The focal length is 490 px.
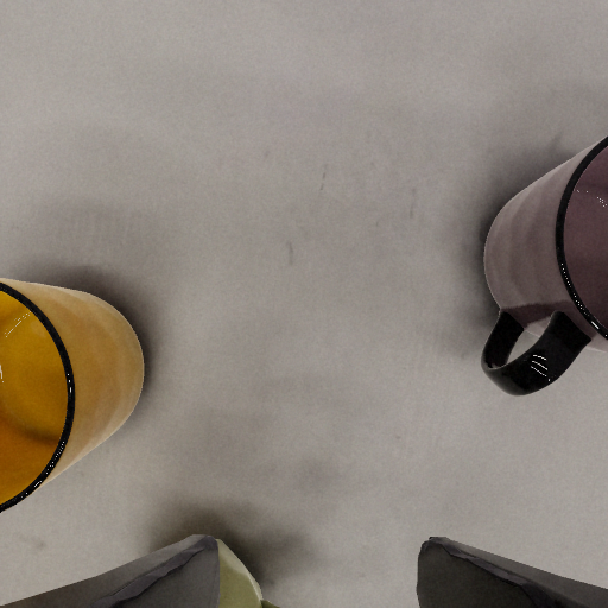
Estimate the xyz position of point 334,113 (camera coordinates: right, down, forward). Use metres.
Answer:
(0.016, -0.102, 0.261)

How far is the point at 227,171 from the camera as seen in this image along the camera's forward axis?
10.30 inches

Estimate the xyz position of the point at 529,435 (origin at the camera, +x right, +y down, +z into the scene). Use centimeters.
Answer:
(12.0, 7.0, 25.8)

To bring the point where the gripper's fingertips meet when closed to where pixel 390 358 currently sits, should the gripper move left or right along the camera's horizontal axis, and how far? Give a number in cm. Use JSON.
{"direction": "right", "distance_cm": 4.3}

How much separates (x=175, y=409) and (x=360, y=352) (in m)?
0.104

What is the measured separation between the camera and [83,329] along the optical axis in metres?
0.195

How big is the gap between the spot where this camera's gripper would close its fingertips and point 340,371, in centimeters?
16.8

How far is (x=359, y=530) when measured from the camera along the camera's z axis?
0.259 metres

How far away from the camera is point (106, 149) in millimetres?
263

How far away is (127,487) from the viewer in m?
0.261

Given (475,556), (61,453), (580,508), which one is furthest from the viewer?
(580,508)

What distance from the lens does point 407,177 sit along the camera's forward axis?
26.0 centimetres

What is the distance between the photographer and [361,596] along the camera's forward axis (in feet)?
0.848

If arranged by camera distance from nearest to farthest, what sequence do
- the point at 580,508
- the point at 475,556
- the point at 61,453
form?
the point at 475,556 → the point at 61,453 → the point at 580,508

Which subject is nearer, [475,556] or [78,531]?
[475,556]

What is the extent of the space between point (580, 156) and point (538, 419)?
0.466 ft

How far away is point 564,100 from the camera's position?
0.259 metres

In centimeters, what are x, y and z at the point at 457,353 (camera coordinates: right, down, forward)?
(8.2, 2.6, 25.9)

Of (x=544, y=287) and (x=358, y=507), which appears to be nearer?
(x=544, y=287)

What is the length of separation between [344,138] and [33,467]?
0.726 feet

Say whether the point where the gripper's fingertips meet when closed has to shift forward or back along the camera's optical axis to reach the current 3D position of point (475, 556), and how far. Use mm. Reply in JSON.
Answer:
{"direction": "back", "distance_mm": 20}

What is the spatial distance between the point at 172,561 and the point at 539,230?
0.557ft

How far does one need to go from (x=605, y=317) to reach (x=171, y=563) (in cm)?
25.2

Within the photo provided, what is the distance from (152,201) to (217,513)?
172 mm

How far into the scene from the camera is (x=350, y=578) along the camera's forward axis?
25.9cm

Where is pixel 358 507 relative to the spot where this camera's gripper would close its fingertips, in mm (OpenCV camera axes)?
(26, 67, 166)

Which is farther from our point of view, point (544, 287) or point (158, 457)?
point (158, 457)
